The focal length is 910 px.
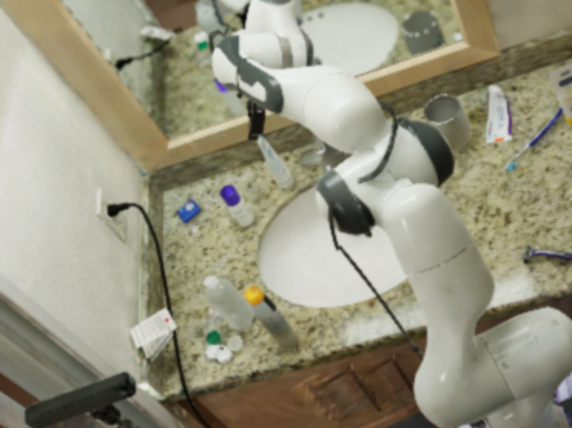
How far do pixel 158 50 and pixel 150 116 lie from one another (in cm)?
19.8

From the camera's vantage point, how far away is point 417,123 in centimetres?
136.3

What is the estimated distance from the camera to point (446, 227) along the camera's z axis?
1267mm

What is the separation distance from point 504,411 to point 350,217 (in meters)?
0.392

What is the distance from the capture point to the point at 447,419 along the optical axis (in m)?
1.318

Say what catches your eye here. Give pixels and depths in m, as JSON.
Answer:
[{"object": "translucent bottle", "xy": [241, 310], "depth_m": 1.861}, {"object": "orange-capped bottle", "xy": [267, 313], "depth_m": 1.733}]

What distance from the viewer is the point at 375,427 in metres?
2.150

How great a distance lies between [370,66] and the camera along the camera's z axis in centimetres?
196.9

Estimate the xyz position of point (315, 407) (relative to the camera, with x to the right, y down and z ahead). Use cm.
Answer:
(6.5, 43.3, 204.8)

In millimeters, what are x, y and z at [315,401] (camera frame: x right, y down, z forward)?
(65, 415, 2025)

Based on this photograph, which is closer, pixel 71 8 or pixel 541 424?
pixel 541 424

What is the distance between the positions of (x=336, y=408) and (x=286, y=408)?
11.6 cm

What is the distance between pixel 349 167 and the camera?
4.418ft

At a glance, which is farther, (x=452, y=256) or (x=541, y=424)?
(x=541, y=424)

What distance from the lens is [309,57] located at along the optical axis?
1.631 meters

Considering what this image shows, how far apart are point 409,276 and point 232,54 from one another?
529 mm

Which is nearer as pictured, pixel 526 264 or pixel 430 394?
pixel 430 394

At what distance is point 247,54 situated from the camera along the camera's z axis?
1.579m
